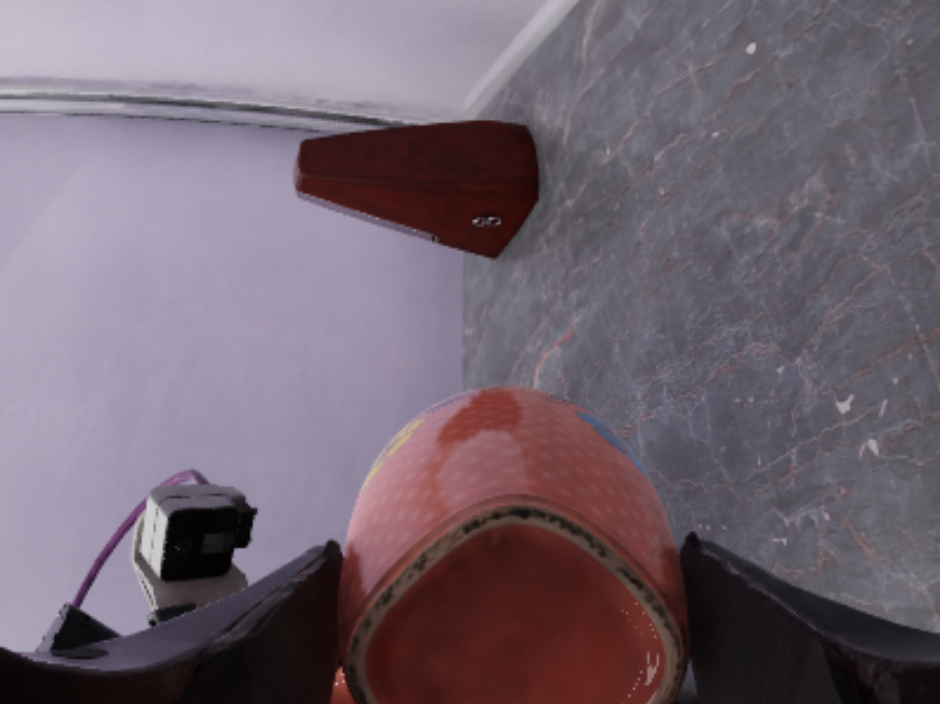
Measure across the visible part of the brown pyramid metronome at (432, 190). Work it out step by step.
True span ≈ 20.2 cm
Edges: (298, 190), (538, 190)
Span in pixels = 538 - 298 = 240 px
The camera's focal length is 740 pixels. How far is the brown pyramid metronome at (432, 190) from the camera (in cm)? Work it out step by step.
Depth = focal length × true span / span in pixels = 740 × 20.2 / 240 = 62.3 cm
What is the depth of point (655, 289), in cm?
45.3
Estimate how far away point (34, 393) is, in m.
0.681
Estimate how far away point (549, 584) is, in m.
0.113
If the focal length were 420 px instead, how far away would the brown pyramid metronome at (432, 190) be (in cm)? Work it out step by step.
Depth = focal length × true span / span in pixels = 420 × 20.2 / 240 = 35.4 cm
